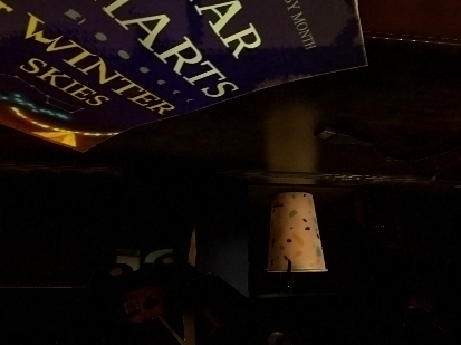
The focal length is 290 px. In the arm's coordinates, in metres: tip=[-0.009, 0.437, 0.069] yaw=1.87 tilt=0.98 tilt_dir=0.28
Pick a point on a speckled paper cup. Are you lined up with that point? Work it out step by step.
Speckled paper cup: pixel (299, 230)
Where the gripper would land, going straight down: (262, 91)
Error right in the image ~ 0.083 m
Error up in the image ~ -0.219 m
Image right, in the arm's axes = (cos(yaw), sin(yaw)) = (cos(1.87), sin(1.87)) = (-0.295, 0.956)
Image up, in the arm's axes = (-sin(yaw), cos(yaw)) = (-0.956, -0.295)
Move = error right * image right + error up * image up = 0.083 * (-0.295, 0.956) + (-0.219) * (-0.956, -0.295) = (0.185, 0.144) m
New position = tip + move = (-0.009, 0.437) + (0.185, 0.144) = (0.176, 0.581) m
Distance to move = sqrt(0.185**2 + 0.144**2) = 0.234 m
Lined up (within 0.02 m)? 0.234 >= 0.02, so no
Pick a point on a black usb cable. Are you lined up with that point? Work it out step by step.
Black usb cable: pixel (323, 132)
Where the gripper would land, going straight down: (262, 91)
Error right in the image ~ 0.057 m
Error up in the image ~ -0.043 m
Image right, in the arm's axes = (cos(yaw), sin(yaw)) = (cos(1.87), sin(1.87)) = (-0.295, 0.956)
Image up, in the arm's axes = (-sin(yaw), cos(yaw)) = (-0.956, -0.295)
Move = error right * image right + error up * image up = 0.057 * (-0.295, 0.956) + (-0.043) * (-0.956, -0.295) = (0.024, 0.067) m
New position = tip + move = (-0.009, 0.437) + (0.024, 0.067) = (0.015, 0.504) m
Distance to move = sqrt(0.024**2 + 0.067**2) = 0.071 m
Lined up (within 0.02 m)? 0.071 >= 0.02, so no
